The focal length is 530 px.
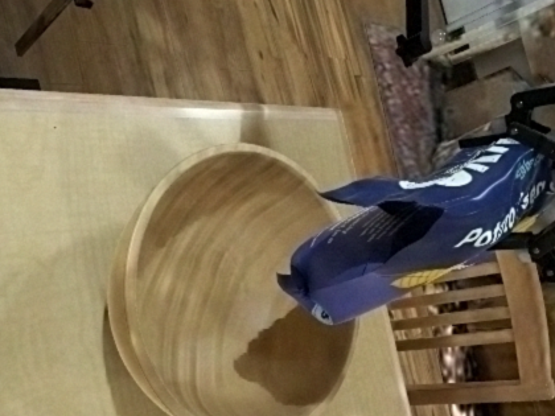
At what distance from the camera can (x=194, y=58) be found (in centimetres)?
169.2

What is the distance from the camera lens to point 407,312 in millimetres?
2191

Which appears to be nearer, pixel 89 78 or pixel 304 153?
pixel 304 153

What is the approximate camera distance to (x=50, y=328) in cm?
49.3

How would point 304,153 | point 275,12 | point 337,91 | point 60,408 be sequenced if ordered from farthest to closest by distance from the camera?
point 337,91, point 275,12, point 304,153, point 60,408

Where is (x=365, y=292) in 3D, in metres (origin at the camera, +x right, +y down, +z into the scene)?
(0.064, 0.061, 0.380)

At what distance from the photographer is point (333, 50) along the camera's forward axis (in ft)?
7.249

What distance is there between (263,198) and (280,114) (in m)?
0.199

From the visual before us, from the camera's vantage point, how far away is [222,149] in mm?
496

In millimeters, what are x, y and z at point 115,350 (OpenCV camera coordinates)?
(-153, 136, 527)

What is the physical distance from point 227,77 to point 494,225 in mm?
1543

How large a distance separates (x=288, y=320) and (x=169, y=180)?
0.244m

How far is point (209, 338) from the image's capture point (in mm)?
584

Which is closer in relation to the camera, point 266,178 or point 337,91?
point 266,178

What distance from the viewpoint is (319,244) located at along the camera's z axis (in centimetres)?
41.9

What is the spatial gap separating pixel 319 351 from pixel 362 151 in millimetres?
1706

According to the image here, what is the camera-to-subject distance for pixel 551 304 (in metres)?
2.050
